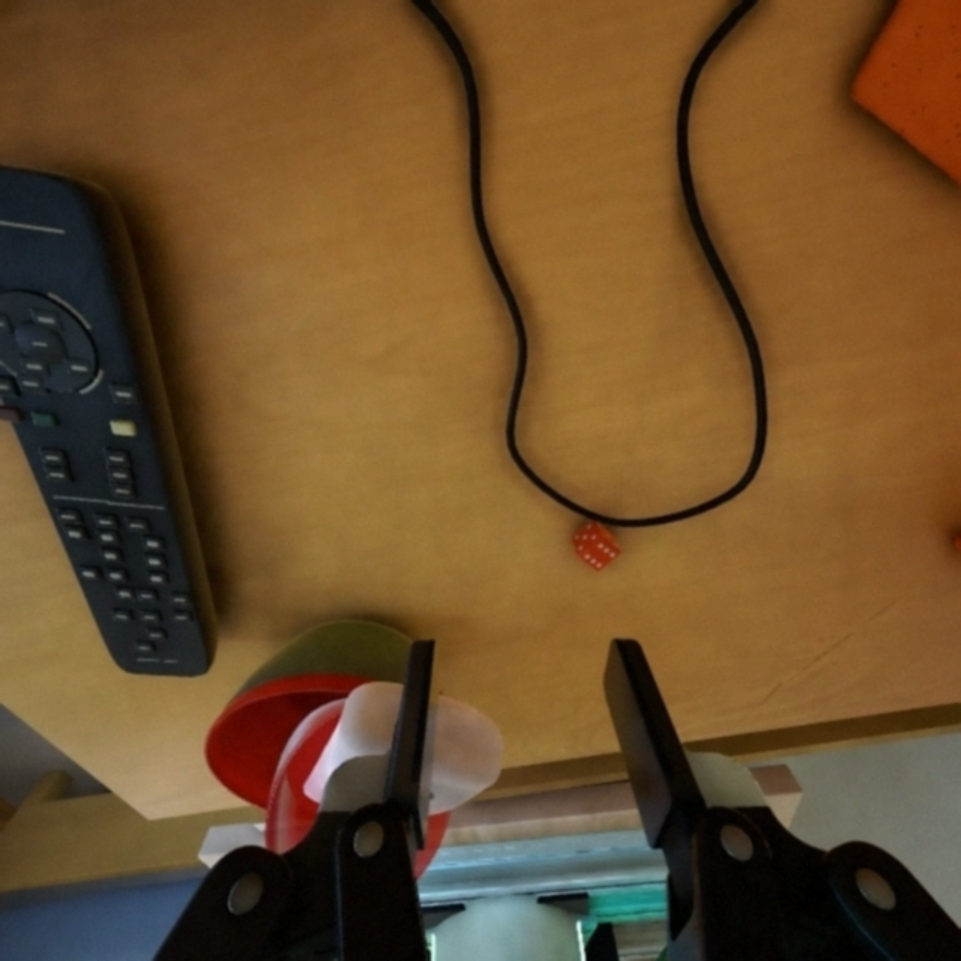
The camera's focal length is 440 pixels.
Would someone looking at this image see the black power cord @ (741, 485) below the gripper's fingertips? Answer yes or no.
no
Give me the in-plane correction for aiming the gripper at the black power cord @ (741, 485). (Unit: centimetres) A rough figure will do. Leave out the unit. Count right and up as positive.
(9, 1)
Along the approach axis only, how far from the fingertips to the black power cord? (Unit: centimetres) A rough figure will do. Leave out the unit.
6
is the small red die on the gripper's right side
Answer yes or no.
yes
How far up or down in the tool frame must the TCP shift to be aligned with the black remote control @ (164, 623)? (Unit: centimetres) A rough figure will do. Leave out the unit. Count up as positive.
-6
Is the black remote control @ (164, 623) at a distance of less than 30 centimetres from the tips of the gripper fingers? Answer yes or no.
yes
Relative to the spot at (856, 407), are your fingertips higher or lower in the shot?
lower
